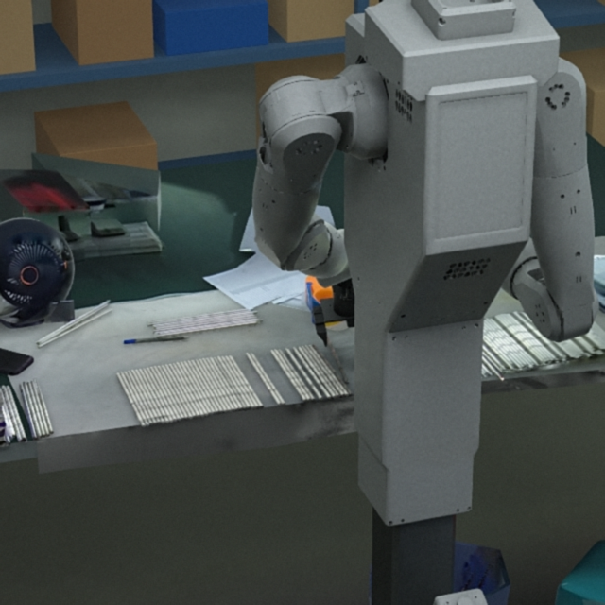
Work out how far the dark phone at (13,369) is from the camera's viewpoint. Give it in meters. 4.36
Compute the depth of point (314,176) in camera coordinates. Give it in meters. 3.53
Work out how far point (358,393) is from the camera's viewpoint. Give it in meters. 3.79
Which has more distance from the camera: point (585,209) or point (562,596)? point (562,596)
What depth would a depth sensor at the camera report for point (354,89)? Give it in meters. 3.43
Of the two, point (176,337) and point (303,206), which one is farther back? point (176,337)
